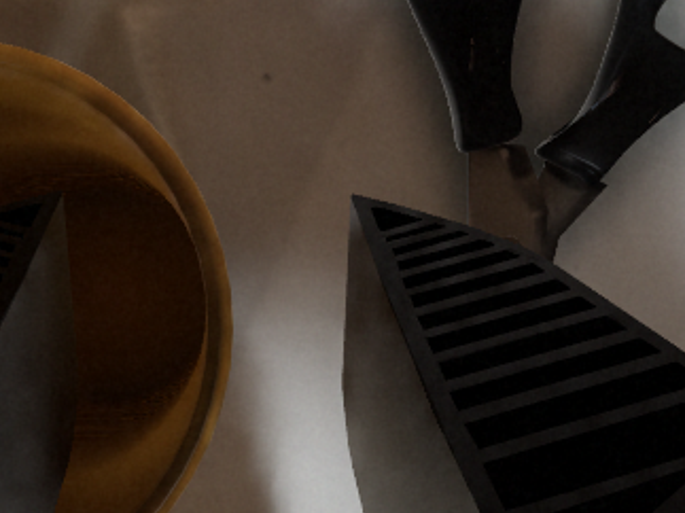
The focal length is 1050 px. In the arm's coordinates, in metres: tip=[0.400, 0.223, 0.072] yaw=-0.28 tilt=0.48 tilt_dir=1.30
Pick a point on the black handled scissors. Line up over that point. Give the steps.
Black handled scissors: at (586, 147)
Going straight down, the gripper lands at: (211, 306)
Offset right in the picture ≈ 0.083 m
Offset up in the picture ≈ 0.030 m
Picture right, in the arm's axes = (cos(yaw), sin(yaw)) = (cos(-0.28), sin(-0.28)) = (0.961, -0.276)
Picture up, in the arm's axes = (-sin(yaw), cos(yaw)) = (0.276, 0.961)
Move = offset right · picture right + offset up · picture up = 0.083 · (0.961, -0.276) + 0.030 · (0.276, 0.961) = (0.088, 0.006) m
Goal = tip + move = (0.400, 0.223) + (0.088, 0.006) = (0.488, 0.229) m
Distance to move = √(0.088² + 0.006²) = 0.088 m
Already lined up (within 0.02 m)? 0.088 ≥ 0.02, so no
